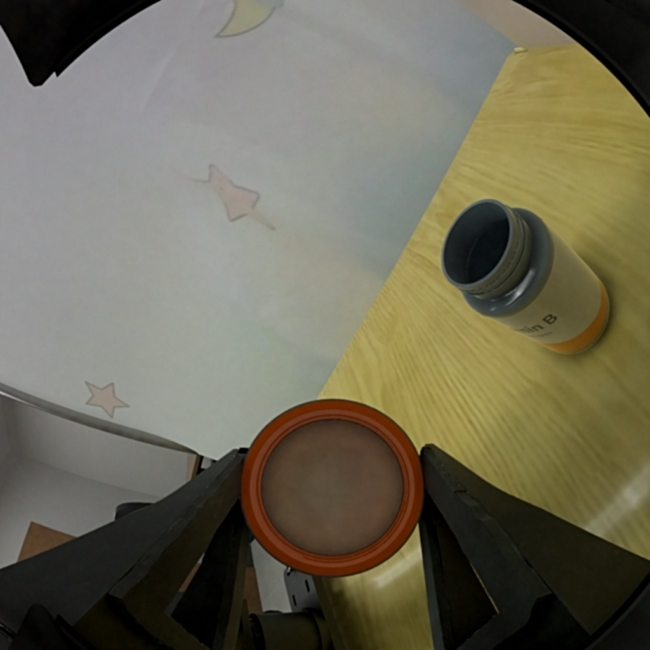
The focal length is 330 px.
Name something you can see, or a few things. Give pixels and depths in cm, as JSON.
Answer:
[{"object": "vitamin jar lid", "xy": [317, 475], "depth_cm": 9.4}]

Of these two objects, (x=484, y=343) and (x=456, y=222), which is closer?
(x=456, y=222)

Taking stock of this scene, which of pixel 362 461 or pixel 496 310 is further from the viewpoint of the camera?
pixel 496 310

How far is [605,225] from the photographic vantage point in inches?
5.53

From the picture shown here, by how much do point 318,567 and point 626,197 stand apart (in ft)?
0.759

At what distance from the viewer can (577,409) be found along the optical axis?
13.7cm

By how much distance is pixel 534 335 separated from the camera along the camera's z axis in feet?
0.436

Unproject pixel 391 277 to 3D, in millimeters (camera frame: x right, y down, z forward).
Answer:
(73, -52, 355)

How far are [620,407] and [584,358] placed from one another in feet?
0.118

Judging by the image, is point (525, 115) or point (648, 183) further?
point (525, 115)

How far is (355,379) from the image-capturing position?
14.45 inches

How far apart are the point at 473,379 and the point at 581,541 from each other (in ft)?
0.634

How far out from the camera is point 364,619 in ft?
0.705

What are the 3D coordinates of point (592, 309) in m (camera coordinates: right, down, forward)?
(0.126, -0.007, 0.121)

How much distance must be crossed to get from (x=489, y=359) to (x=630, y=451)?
11.6cm

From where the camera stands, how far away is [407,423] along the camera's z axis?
0.870 feet

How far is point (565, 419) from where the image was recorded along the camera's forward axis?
14.3cm

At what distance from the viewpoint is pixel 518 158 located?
0.704 ft
